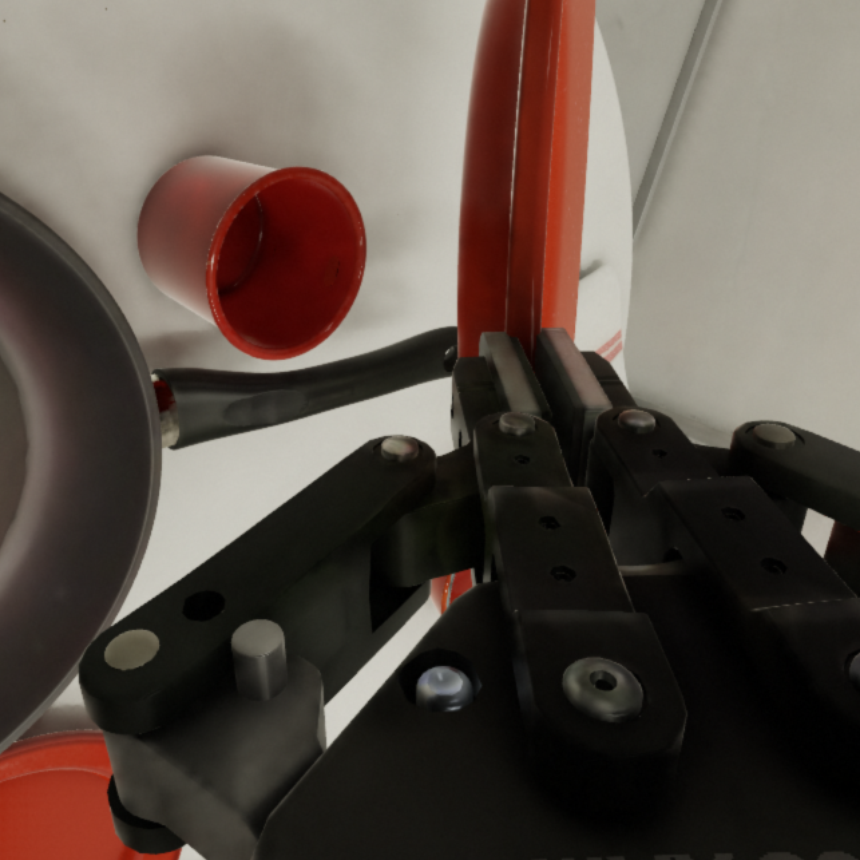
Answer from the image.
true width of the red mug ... 4.4 inches.
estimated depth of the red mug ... 18.1 inches.
